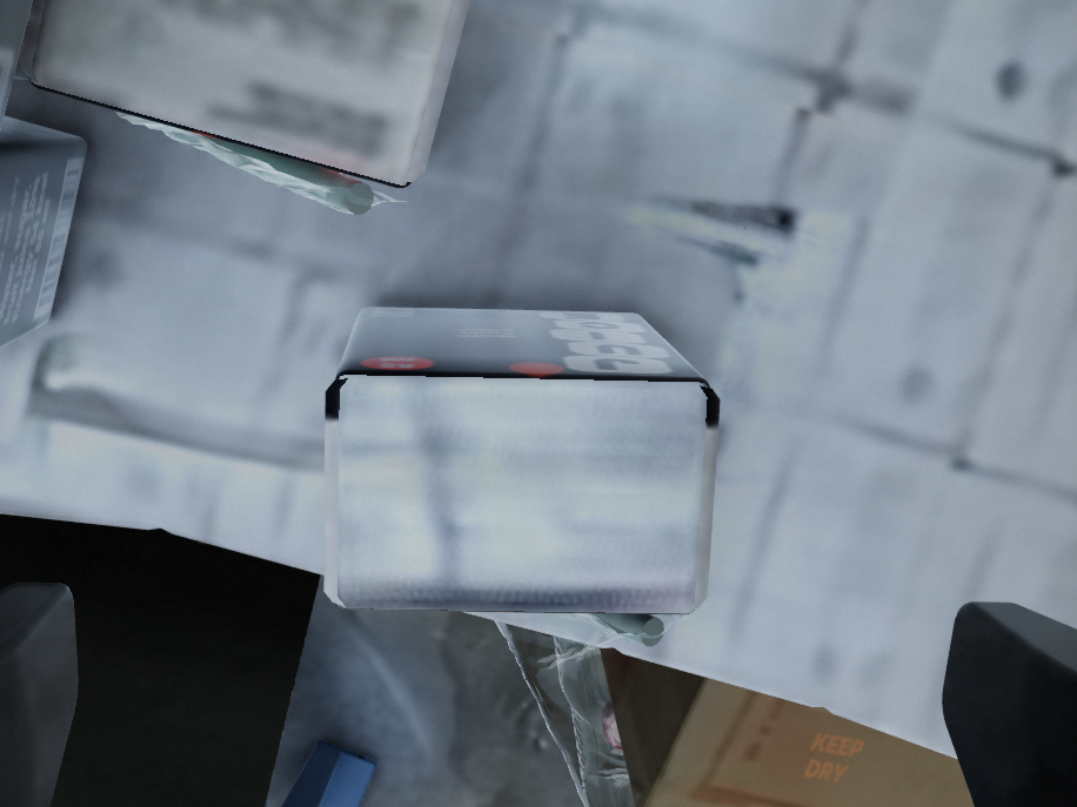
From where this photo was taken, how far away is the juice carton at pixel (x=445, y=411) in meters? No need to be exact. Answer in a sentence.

That's 0.17 m.

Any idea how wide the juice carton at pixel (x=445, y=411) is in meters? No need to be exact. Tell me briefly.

About 0.05 m.

